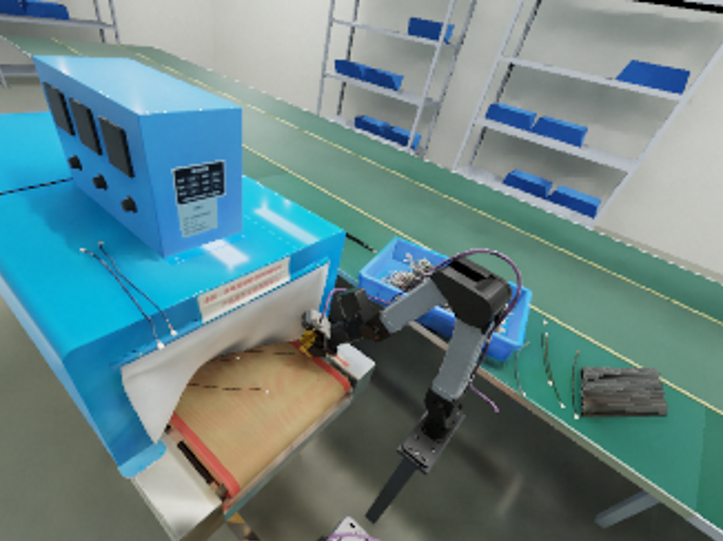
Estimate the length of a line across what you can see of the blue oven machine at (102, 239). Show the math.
Actual size ≈ 44.9 cm
Edges: (8, 303), (241, 147)
Size in pixels = √((241 - 8)² + (303 - 147)²) = 280 px
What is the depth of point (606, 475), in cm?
149.7
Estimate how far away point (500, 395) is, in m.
1.743
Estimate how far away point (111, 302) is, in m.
0.530
